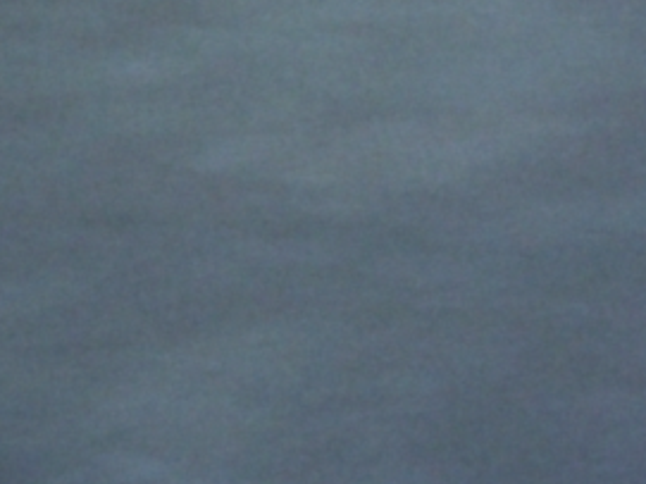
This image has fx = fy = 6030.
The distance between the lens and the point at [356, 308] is forty-five centimetres.
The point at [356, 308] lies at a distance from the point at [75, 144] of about five centimetres.
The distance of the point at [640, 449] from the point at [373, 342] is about three centimetres.
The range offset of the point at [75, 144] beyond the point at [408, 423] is seven centimetres.
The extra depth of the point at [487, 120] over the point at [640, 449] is eight centimetres.
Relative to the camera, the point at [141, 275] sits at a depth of forty-six centimetres.
